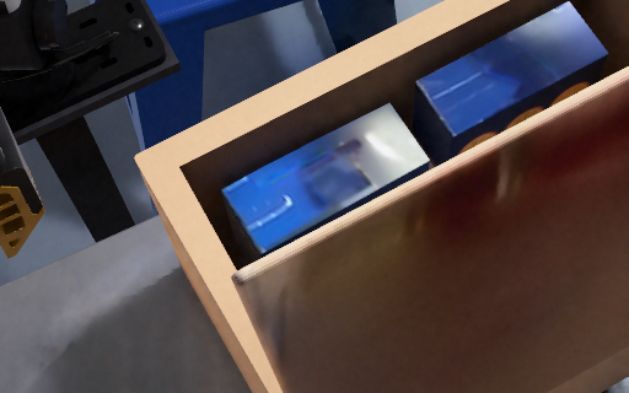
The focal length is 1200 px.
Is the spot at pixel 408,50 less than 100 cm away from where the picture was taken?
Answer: Yes.
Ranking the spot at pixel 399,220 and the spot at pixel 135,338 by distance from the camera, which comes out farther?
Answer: spot at pixel 135,338
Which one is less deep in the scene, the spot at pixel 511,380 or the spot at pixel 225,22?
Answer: spot at pixel 511,380
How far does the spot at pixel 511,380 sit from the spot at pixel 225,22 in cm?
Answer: 67.6
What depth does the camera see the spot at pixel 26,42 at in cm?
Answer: 79.3
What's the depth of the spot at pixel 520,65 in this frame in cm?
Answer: 73.4
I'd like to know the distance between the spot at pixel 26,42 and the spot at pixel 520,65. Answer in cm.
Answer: 32.1
